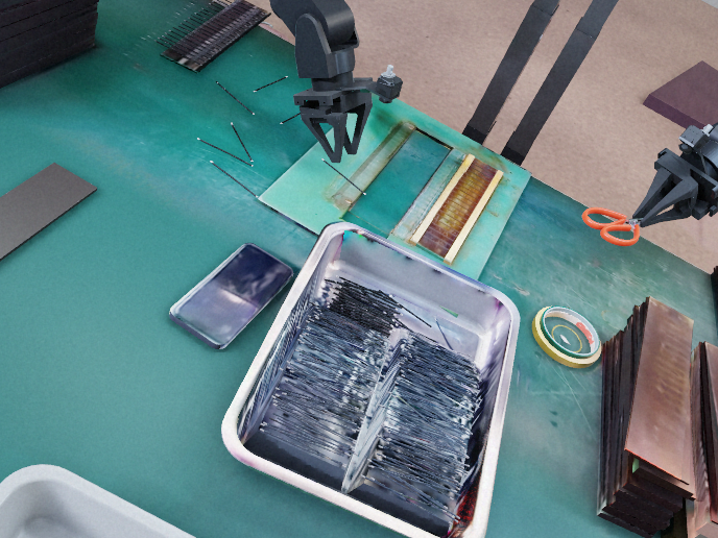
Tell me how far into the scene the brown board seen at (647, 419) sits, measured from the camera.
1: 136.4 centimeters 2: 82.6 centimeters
2
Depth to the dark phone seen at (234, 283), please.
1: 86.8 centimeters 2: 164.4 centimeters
1
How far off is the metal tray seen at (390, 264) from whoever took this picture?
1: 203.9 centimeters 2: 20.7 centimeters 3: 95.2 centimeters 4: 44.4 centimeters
3
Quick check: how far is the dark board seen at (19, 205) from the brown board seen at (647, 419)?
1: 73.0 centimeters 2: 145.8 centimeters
1
